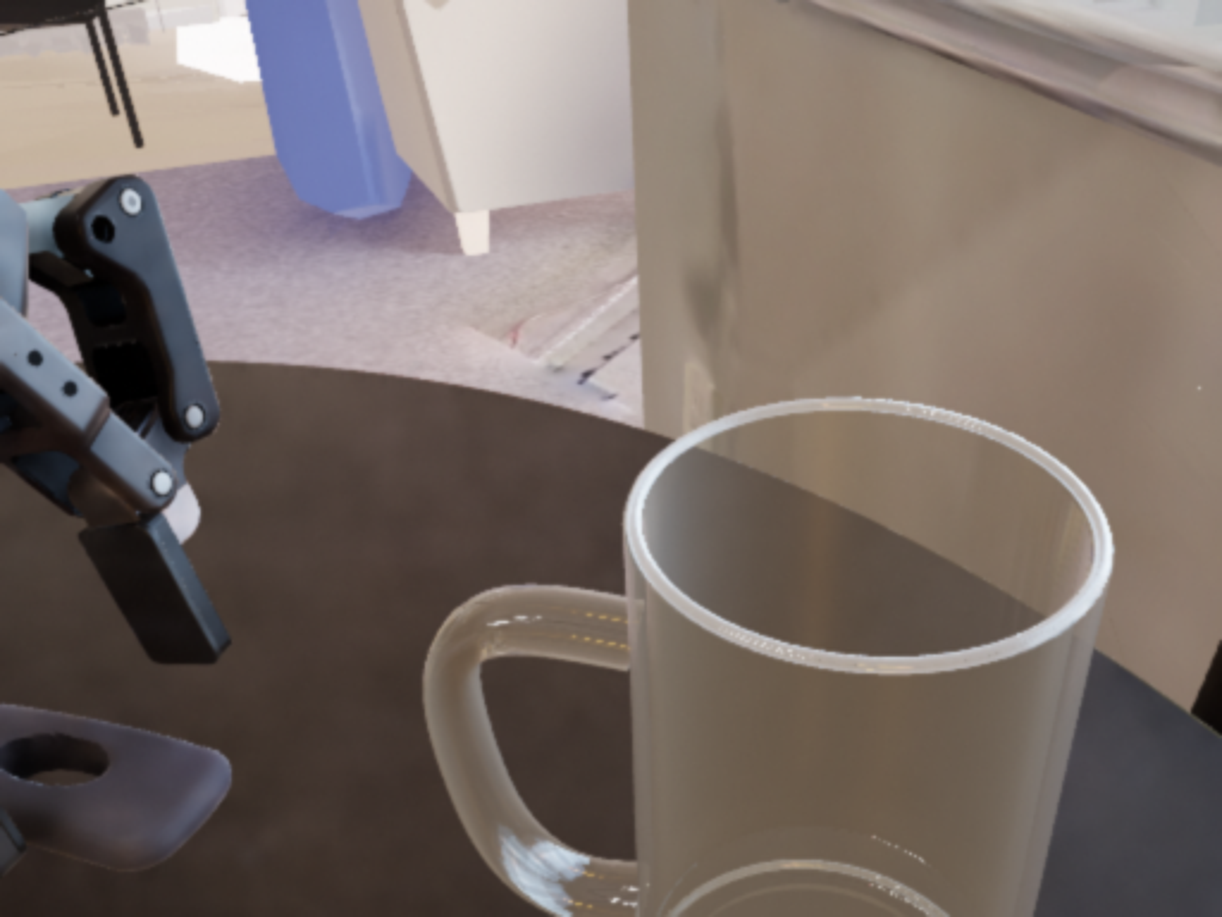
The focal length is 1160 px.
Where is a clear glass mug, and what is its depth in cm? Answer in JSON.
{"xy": [776, 598], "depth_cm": 27.1}
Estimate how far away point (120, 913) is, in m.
0.327
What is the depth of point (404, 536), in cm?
48.1
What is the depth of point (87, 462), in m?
0.235
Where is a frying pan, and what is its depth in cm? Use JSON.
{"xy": [161, 779], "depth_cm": 24.1}
